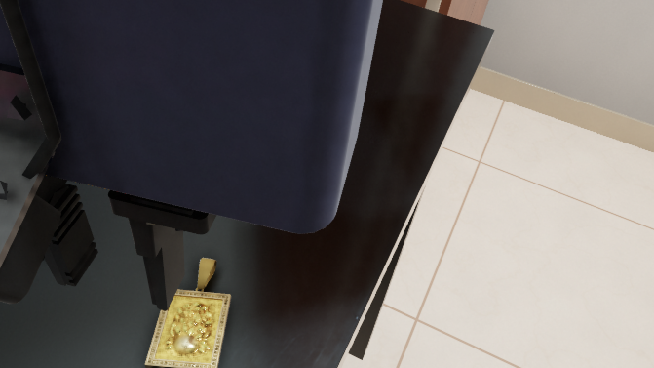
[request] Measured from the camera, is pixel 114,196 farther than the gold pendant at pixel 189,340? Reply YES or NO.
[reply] NO
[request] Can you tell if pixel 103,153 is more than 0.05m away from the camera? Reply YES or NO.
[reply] YES
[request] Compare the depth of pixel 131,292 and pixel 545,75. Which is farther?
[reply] Pixel 545,75
